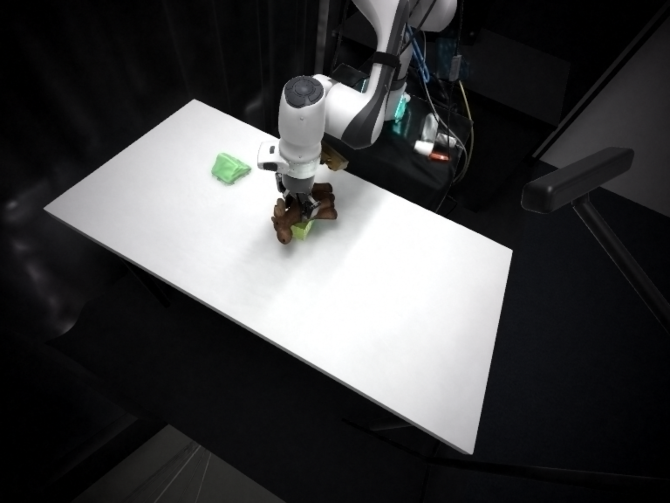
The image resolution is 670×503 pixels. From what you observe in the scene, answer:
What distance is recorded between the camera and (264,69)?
5.803ft

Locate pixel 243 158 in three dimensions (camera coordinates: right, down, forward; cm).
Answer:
(-29.9, -30.5, 103.5)

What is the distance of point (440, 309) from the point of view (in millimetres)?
855

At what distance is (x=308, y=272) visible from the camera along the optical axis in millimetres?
856

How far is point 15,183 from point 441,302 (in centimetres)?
129.3

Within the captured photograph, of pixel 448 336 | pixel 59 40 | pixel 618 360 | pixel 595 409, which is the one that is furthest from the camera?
pixel 618 360

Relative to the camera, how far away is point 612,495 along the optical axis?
1.35m

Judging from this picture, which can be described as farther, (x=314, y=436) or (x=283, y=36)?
(x=283, y=36)

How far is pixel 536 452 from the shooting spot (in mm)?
1393

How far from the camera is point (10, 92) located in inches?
33.14

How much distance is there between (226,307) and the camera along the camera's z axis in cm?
77.4

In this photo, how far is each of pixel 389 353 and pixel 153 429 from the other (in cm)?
98.5

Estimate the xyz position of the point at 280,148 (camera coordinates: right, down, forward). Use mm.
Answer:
(-109, -206, 631)

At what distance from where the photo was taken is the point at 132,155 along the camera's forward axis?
0.97 meters

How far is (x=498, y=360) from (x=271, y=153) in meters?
1.53

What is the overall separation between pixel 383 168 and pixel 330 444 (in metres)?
1.11

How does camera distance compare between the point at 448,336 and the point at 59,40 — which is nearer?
the point at 448,336
